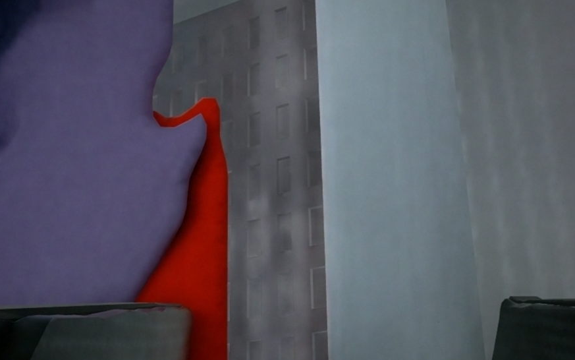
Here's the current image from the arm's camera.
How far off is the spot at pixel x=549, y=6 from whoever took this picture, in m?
0.185 m or so.
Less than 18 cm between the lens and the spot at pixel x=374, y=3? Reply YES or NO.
YES
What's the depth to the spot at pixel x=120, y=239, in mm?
Roughly 96 mm from the viewpoint.
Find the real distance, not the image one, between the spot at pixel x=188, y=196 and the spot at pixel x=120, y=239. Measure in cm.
Approximately 1.1 cm.
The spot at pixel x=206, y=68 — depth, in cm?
The camera is 22.7 cm from the spot at pixel x=206, y=68.
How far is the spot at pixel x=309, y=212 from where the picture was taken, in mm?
About 194 mm from the camera.
